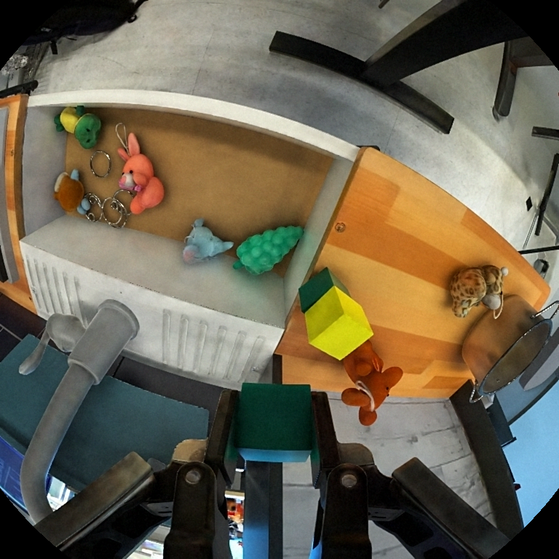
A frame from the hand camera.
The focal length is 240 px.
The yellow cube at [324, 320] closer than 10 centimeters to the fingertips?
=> Yes.
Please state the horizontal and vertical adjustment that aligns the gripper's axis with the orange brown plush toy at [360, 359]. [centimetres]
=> 7.8 right / 5.6 down
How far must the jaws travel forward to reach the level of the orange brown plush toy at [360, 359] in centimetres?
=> 10.0
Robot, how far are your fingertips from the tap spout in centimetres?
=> 16.1
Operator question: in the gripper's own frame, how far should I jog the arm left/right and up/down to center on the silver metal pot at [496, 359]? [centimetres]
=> 23.2 right / 5.3 down
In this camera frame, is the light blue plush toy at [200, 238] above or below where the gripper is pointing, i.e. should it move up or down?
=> up
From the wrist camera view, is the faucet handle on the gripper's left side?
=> Yes.
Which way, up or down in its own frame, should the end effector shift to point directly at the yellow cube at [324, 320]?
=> up
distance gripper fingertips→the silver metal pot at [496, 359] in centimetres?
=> 24.5
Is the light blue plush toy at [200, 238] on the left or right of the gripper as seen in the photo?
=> left
